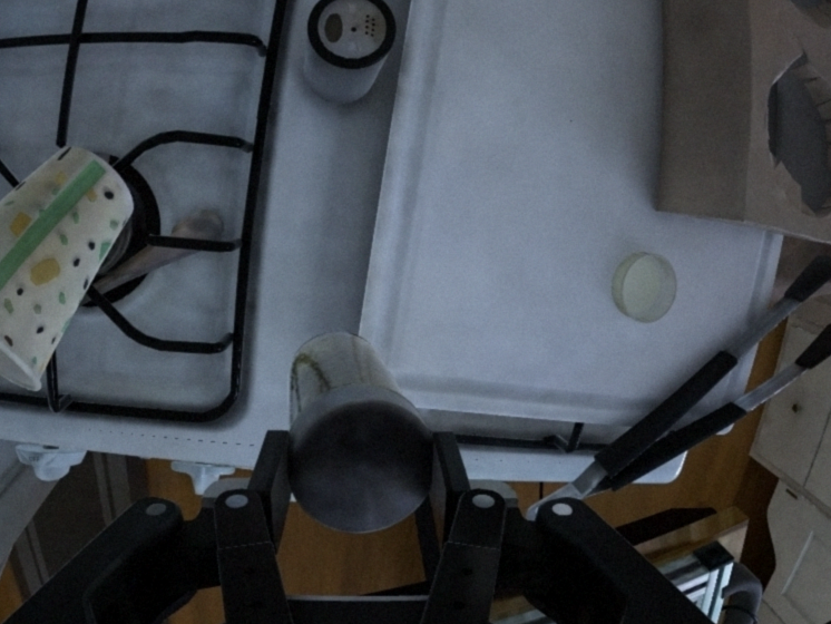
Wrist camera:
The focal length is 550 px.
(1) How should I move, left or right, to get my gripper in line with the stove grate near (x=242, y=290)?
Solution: left
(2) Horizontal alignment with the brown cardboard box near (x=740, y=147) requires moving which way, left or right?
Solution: right
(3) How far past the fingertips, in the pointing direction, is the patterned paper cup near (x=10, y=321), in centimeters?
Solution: 5.0
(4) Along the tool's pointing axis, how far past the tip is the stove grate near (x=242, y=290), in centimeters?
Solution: 16.2
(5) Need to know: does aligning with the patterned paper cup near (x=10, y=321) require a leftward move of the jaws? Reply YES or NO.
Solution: YES
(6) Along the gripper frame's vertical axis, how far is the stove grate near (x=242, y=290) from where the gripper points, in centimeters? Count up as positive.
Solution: +1.6
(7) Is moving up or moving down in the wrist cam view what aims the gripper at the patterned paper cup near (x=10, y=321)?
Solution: up
